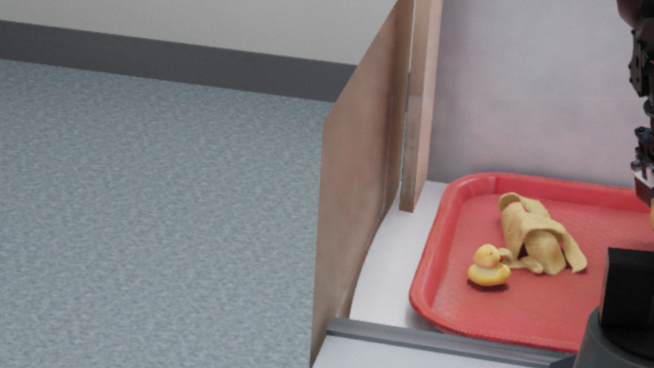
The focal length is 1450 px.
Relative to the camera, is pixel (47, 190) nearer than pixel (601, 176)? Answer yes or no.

No

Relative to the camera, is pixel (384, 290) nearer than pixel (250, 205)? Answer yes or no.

Yes

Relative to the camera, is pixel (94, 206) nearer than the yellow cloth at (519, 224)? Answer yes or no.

No

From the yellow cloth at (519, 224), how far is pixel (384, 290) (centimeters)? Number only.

13.0

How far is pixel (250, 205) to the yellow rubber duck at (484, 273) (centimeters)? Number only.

186.2

